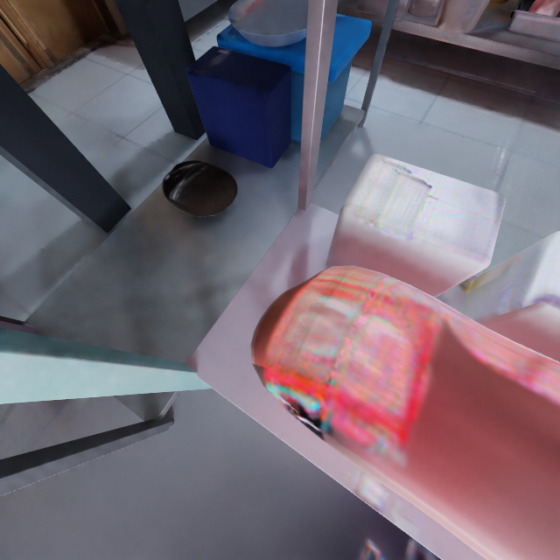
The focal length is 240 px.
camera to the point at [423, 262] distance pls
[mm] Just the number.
326

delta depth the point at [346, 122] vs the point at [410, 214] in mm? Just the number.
710

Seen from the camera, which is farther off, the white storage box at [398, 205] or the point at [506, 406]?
white storage box at [398, 205]

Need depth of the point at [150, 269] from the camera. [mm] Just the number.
771

